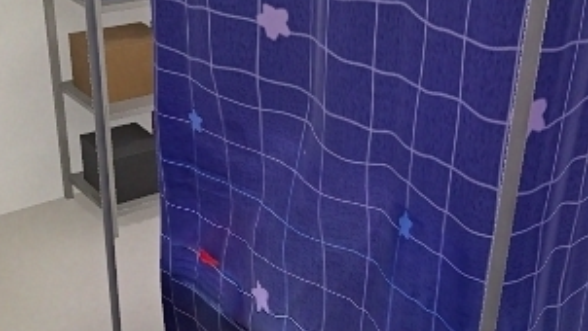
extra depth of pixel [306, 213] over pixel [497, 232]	0.56 m
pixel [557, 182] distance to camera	1.35 m
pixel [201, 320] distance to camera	2.16 m
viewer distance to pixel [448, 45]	1.31 m
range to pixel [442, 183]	1.39 m
